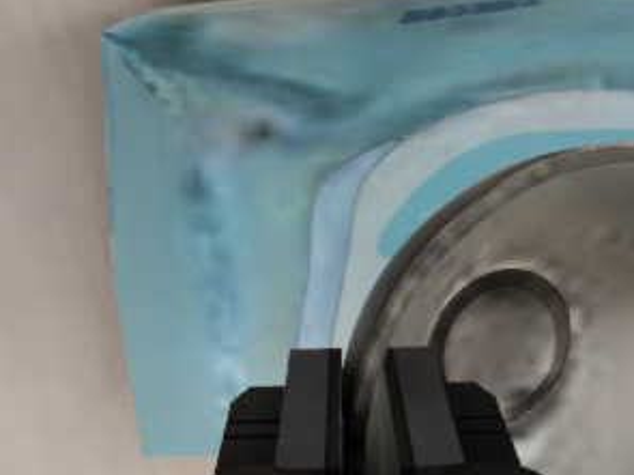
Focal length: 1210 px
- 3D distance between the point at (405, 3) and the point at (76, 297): 4.2 in
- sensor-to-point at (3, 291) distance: 11.4 in
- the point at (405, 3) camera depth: 10.4 in
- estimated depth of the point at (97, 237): 11.5 in
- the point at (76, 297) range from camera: 11.6 in
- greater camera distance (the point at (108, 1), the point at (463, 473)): the point at (108, 1)
